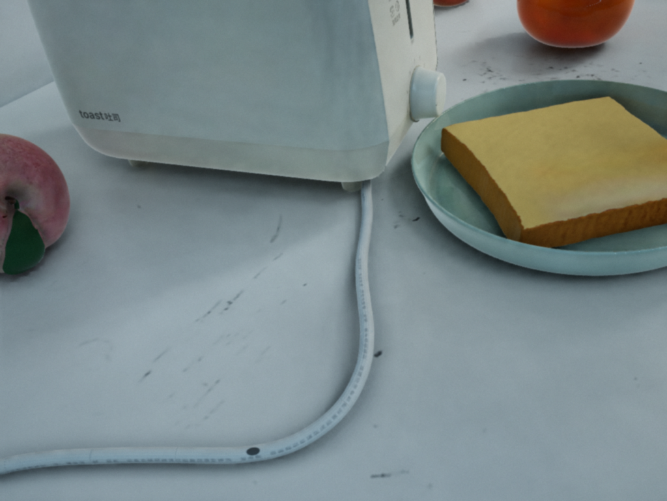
What depth would a depth sensor at the camera report for the white power cord near (161, 453) (centimeters)?
~25.7 cm
Who is nearer to the camera, pixel (311, 276) or pixel (151, 193)?
pixel (311, 276)
Pixel (411, 403) is it farther from camera than pixel (245, 273)?
no
